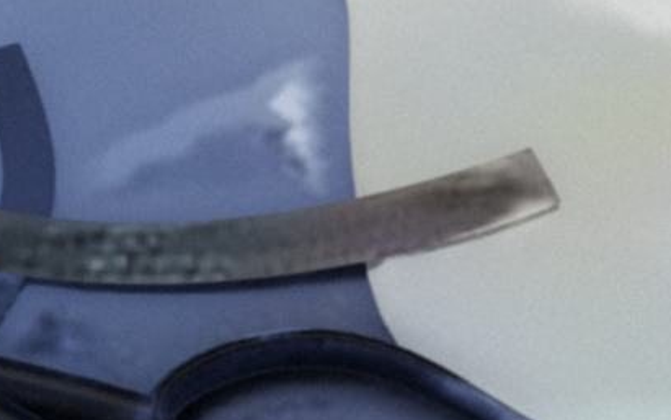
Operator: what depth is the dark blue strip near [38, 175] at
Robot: 0.962 meters
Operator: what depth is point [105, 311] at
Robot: 0.952 meters
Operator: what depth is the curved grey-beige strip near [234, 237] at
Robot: 0.956 meters
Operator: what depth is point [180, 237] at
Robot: 0.956 meters
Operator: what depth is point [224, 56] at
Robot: 0.978 meters
